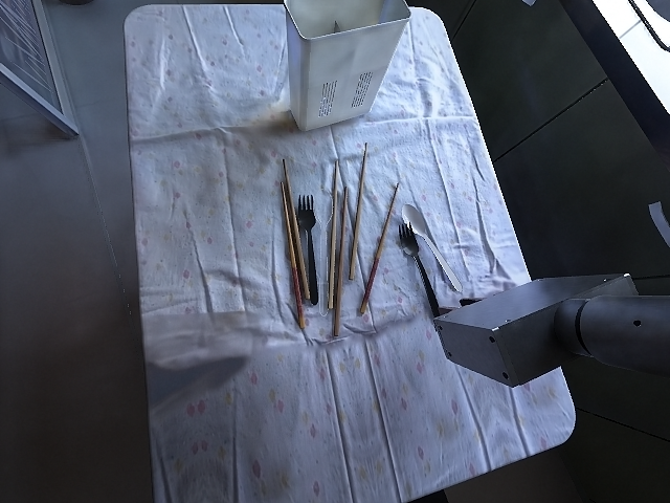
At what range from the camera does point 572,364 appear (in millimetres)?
846

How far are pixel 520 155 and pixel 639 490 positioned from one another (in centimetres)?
108.6

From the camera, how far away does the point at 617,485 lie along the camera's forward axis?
0.851 m

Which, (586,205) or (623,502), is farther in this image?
(623,502)

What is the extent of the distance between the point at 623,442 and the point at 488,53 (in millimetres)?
1230

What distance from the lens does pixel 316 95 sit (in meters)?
0.378

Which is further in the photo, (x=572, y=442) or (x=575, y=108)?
(x=572, y=442)

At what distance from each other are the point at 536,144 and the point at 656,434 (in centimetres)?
84.4

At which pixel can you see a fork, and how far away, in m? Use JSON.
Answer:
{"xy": [409, 247], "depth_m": 0.430}

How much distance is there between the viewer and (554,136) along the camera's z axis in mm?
666

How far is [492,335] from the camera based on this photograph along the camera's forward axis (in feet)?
0.628

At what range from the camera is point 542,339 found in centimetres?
19.6

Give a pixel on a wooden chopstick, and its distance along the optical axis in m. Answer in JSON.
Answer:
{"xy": [299, 249], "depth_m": 0.398}

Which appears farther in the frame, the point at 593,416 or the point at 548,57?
the point at 593,416

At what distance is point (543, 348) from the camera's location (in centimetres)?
19.5

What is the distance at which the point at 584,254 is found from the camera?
69.7 centimetres

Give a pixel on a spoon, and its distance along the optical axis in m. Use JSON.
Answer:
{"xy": [416, 222], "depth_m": 0.442}

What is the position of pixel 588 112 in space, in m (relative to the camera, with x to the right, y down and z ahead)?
(0.579, -0.316, 0.587)

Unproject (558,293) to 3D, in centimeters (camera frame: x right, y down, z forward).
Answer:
(19.4, 3.7, 22.3)

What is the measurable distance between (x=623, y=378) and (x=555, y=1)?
974 mm
